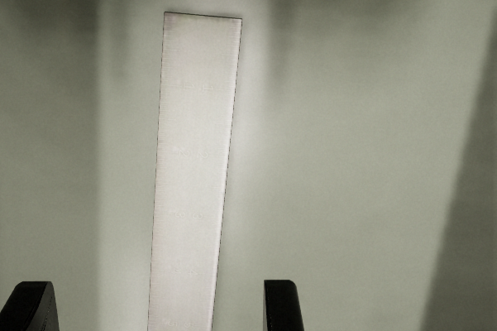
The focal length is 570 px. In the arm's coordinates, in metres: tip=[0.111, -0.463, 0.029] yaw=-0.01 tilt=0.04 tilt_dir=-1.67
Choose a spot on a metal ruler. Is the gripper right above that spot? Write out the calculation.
Metal ruler: pixel (189, 65)
Going straight down, the gripper lands at: (189, 150)
Gap right in the image: about 0.001 m
Gap up in the image: about 0.031 m
Image right, in the arm's axes = (cos(yaw), sin(yaw)) = (cos(-0.01), sin(-0.01)) = (1.000, -0.010)
Image up, in the arm's axes = (-sin(yaw), cos(yaw)) = (0.010, 1.000)
Move = gap right * image right + gap up * image up = 0.001 * (1.000, -0.010) + 0.031 * (0.010, 1.000) = (0.001, 0.031) m
New position = tip + move = (0.111, -0.463) + (0.001, 0.031) = (0.112, -0.432) m
Length of the move = sqrt(0.001^2 + 0.031^2) = 0.031 m
Lined up (within 0.02 m)? 0.031 >= 0.02, so no
